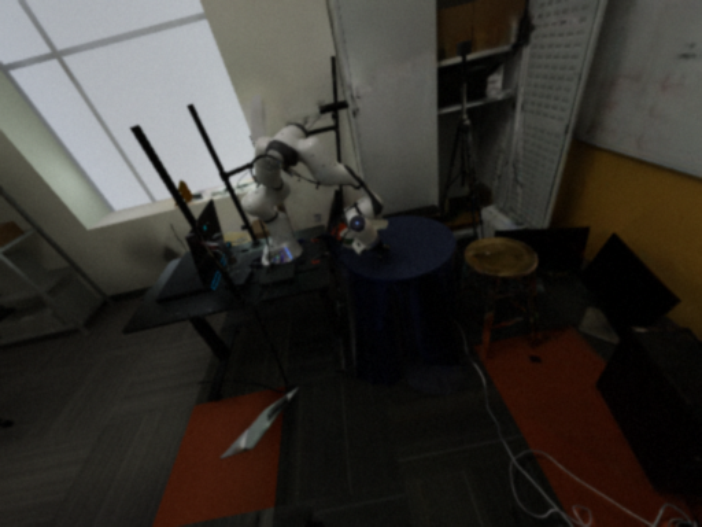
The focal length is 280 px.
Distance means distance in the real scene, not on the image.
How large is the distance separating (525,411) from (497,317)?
24.32 inches

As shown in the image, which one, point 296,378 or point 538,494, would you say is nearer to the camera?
point 538,494

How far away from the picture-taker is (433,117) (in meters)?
2.028

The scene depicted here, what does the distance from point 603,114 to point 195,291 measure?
8.122ft

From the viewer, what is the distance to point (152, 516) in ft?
4.590

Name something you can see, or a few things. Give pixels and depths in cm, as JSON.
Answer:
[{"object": "stool", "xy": [524, 260], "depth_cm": 144.9}]

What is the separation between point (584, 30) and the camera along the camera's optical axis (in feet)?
4.708

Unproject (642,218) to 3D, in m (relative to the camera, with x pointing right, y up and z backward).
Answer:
(1.615, 0.247, -1.577)

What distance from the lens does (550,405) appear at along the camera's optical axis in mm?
1435

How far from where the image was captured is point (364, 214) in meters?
1.206

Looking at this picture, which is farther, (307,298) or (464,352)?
(307,298)

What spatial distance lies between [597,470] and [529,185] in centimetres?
172.7

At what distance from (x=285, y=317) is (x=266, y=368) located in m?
0.460

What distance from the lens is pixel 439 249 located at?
142.7 centimetres

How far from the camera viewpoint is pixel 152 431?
176.0 cm

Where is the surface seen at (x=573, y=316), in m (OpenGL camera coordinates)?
(1.414, -0.335, -1.807)

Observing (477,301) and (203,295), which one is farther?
(477,301)

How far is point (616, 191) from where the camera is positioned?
169.2 cm
